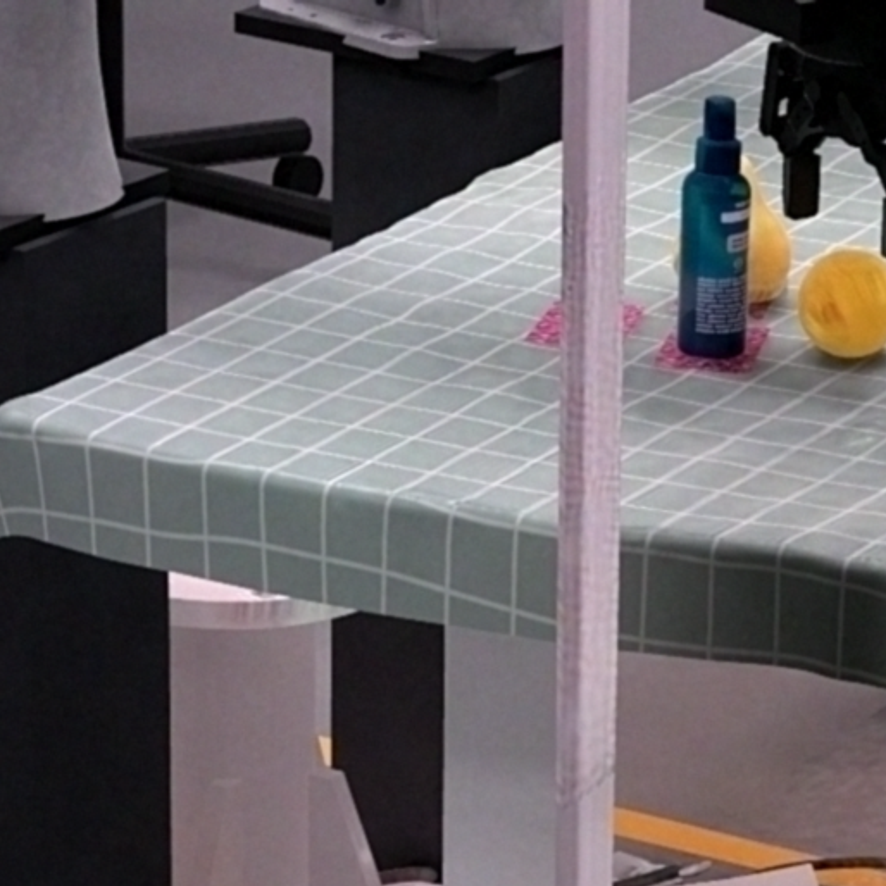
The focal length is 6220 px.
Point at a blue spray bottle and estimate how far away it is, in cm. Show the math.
Location: (707, 252)
Edge pixels: (711, 358), (717, 141)
Size in the image = sqrt((717 - 711)^2 + (358 - 141)^2) = 217 px
Real size ≈ 12.8 cm
Distance = focal length * real size / size in the image = 6220 * 12.8 / 217 = 366.9 cm
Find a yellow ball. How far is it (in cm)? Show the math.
Location: (836, 318)
Edge pixels: (850, 250), (850, 356)
Size in the image = 356 - 250 = 106 px
Real size ≈ 6.2 cm
Distance = focal length * real size / size in the image = 6220 * 6.2 / 106 = 363.8 cm
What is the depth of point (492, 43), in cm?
421.7
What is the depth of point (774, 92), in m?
3.634
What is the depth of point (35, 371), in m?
3.832
